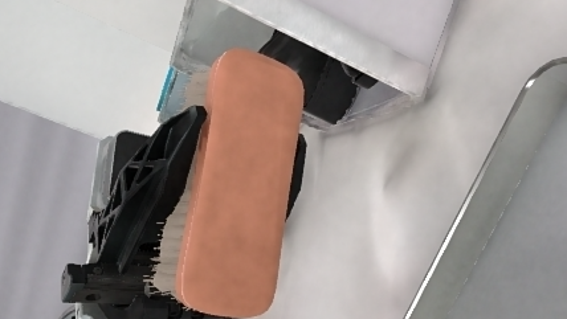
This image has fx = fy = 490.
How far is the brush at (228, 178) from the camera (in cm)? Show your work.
Physical size ≈ 8.7 cm
Endpoints: (204, 312), (252, 51)
Size in pixels = √((252 − 204)² + (312 − 51)²) = 265 px
Distance from the camera = focal length × physical size / size in pixels = 490 × 8.7 / 265 = 16.1 cm
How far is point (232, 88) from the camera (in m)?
0.16
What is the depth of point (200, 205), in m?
0.16
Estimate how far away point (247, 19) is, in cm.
52.0
